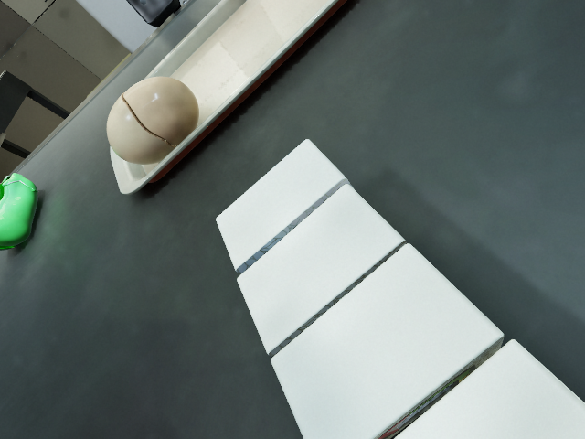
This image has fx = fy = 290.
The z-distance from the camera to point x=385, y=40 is 146 mm.
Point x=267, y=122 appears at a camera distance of 168 mm.
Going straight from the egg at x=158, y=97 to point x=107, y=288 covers 113 mm.
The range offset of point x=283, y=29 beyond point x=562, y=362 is 140 mm.
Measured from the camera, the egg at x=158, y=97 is 167 mm away.
